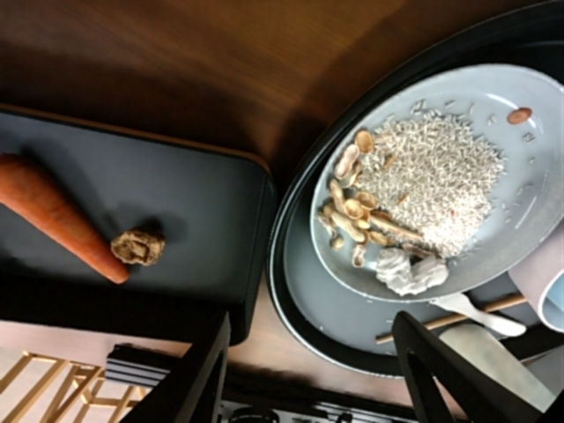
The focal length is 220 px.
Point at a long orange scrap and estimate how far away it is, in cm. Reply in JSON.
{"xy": [24, 179], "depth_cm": 15.0}
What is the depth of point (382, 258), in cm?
18.4
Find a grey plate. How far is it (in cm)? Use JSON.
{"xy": [481, 98], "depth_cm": 14.1}
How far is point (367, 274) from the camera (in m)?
0.211
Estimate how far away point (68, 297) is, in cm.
21.4
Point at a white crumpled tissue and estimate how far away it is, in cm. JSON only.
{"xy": [397, 274], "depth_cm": 18.6}
